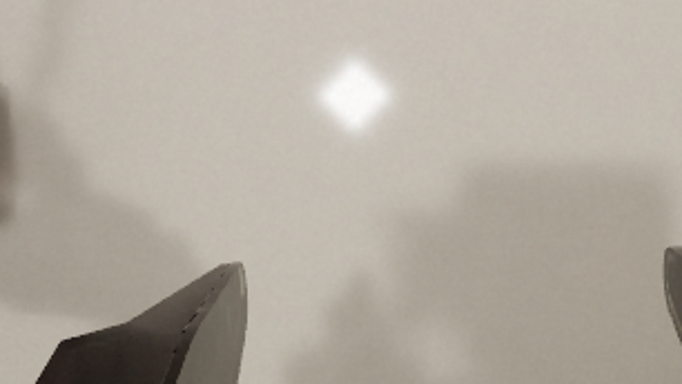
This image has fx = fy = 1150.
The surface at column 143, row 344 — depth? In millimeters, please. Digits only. 104
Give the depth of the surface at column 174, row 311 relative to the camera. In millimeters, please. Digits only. 115
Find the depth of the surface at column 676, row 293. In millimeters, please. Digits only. 133
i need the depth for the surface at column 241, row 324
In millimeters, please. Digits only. 136
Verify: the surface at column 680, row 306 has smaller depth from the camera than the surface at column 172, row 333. No
